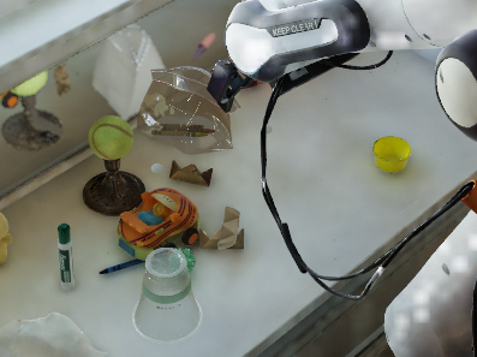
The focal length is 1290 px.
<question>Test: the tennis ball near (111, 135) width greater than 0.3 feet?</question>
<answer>No</answer>
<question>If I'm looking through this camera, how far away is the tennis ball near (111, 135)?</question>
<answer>6 feet from the camera.</answer>
